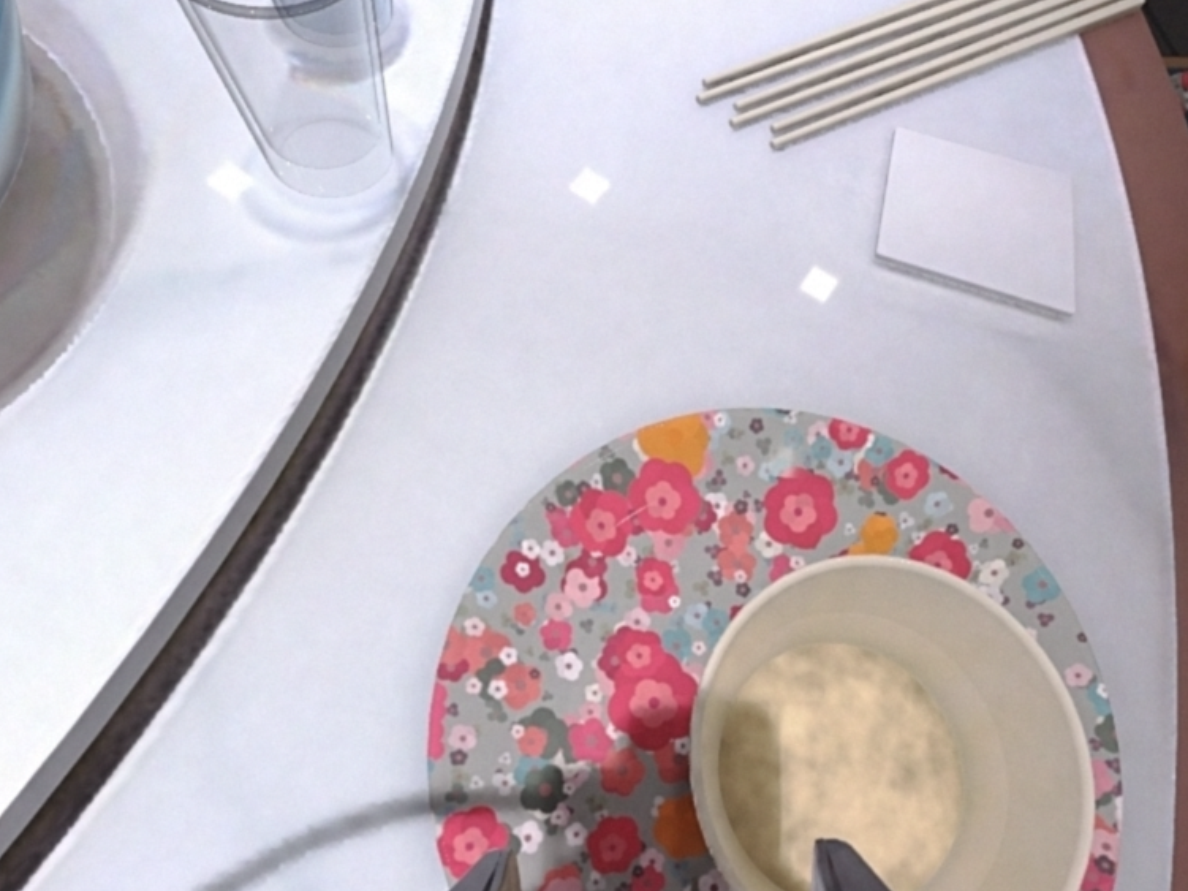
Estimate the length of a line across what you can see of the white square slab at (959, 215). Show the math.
True size ~ 9.2 cm
Edges: (884, 194), (1073, 247)
Size in the image = sqrt((1073 - 884)**2 + (247 - 194)**2) = 196 px
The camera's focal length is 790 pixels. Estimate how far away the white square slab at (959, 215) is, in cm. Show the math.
Depth = focal length * true size / size in the image = 790 * 9.2 / 196 = 37.1 cm
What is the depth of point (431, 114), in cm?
30.0
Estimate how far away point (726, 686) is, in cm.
22.7
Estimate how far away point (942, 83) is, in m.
0.40
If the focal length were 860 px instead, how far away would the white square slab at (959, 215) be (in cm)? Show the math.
Depth = focal length * true size / size in the image = 860 * 9.2 / 196 = 40.4 cm
